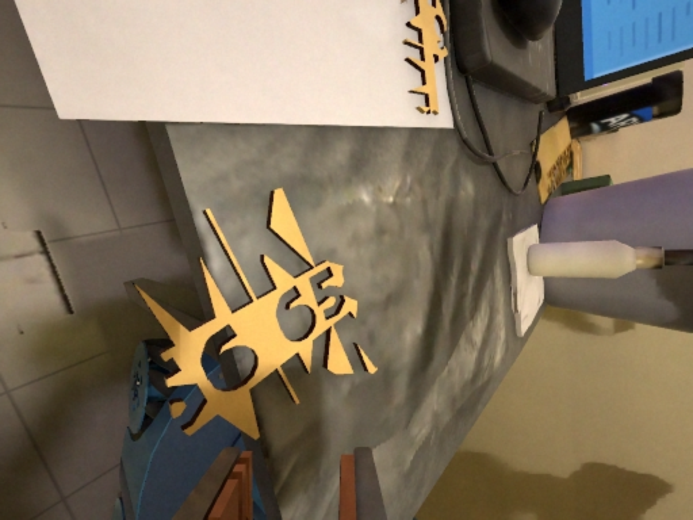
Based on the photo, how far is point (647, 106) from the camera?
42.7 centimetres

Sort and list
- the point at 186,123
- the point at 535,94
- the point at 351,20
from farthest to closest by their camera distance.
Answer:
the point at 535,94, the point at 351,20, the point at 186,123

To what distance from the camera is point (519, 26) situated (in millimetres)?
204

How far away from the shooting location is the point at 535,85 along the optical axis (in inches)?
10.83

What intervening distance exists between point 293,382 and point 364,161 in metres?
0.10

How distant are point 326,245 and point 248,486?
0.08 metres

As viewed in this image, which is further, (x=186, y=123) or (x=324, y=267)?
(x=324, y=267)

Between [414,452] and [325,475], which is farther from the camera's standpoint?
[414,452]

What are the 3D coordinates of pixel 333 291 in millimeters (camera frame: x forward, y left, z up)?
(121, 6, -14)

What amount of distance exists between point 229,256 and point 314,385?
63 millimetres

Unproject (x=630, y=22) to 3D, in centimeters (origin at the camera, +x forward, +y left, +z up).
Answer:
(30.5, -30.9, 25.9)

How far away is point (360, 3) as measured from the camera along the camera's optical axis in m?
0.13

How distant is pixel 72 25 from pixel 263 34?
52 mm

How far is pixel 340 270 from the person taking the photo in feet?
0.39

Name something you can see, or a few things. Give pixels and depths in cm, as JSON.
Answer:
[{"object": "long tan spiky strip", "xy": [421, 6], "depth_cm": 16.0}, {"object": "small bottle", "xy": [619, 264], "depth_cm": 25.3}, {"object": "white square slab", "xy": [523, 290], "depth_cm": 29.4}]

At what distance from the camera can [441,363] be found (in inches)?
7.38

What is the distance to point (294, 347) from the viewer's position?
4.04 inches

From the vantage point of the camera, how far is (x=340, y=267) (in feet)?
0.39
